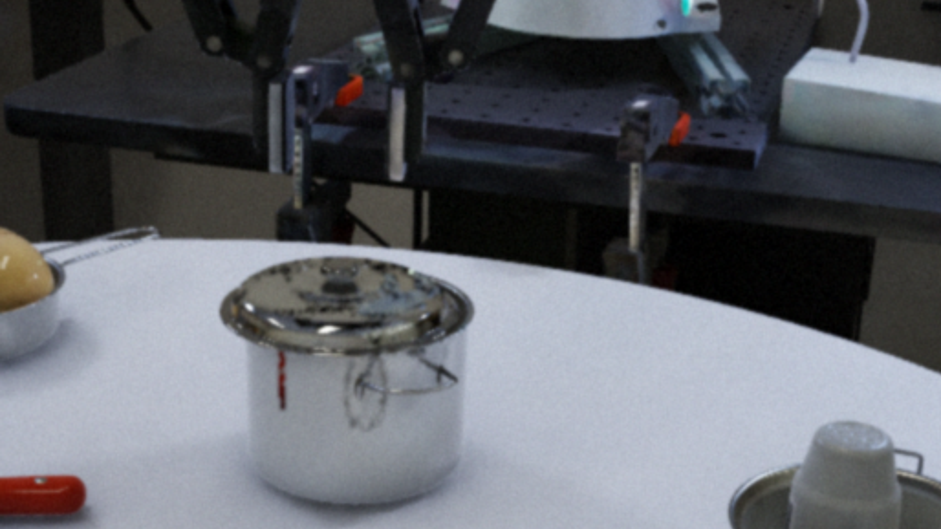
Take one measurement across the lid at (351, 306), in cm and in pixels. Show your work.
True size ≈ 9.5 cm
Endpoints: (219, 306), (457, 306)
Apparent size = 457 - 219 = 238 px
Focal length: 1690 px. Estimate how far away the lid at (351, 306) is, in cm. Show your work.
Depth = focal length * true size / apparent size = 1690 * 9.5 / 238 = 67.5 cm
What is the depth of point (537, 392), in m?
0.784
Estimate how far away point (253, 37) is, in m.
0.625
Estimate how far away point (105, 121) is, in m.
1.011
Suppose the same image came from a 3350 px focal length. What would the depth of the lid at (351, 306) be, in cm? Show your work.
Depth = focal length * true size / apparent size = 3350 * 9.5 / 238 = 133.7 cm
